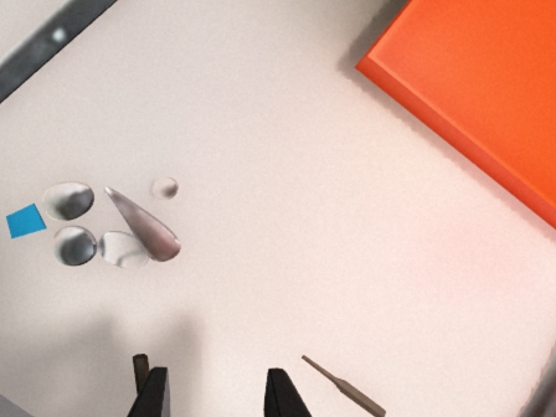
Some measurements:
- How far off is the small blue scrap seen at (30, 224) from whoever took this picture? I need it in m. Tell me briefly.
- From the lens, the small blue scrap seen at (30, 224) is about 0.135 m away.
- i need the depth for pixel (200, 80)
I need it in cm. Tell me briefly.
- The depth of pixel (200, 80) is 14.2 cm.
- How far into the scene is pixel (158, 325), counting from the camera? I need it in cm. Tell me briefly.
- Pixel (158, 325) has a depth from the camera of 14.6 cm.
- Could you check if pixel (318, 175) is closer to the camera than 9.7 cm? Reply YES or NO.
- NO
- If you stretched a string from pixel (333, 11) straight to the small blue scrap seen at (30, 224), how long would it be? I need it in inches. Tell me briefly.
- The estimated distance from the small blue scrap seen at (30, 224) to pixel (333, 11) is 4.1 in.
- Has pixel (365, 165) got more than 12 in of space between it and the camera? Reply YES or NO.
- NO
